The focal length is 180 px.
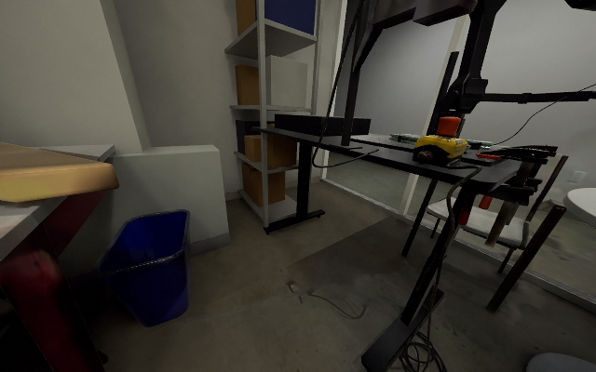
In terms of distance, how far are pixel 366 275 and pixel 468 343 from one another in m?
0.482

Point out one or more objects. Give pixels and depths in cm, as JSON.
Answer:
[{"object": "yellow emergency stop box", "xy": [427, 150], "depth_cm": 40.4}, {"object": "white chair", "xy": [548, 171], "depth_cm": 93.9}]

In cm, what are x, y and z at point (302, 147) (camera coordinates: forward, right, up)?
(130.2, 3.1, 28.2)

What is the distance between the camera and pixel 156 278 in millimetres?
687

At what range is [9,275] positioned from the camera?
12.74 inches

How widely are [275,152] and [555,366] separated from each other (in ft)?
5.385

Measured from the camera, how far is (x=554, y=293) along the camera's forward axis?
1.065 m

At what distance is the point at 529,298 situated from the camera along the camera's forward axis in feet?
3.355

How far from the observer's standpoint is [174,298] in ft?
2.516

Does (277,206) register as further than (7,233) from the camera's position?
Yes

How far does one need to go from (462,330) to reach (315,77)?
5.288ft

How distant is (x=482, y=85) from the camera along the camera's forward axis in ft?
1.668

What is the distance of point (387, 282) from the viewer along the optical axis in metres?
1.072

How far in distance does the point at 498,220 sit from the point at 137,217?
1399 millimetres

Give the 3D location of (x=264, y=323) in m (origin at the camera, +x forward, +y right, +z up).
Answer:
(0.825, -0.157, -0.634)

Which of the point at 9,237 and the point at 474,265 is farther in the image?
the point at 474,265

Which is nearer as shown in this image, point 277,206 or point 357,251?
point 357,251

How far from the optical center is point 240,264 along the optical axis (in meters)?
1.130
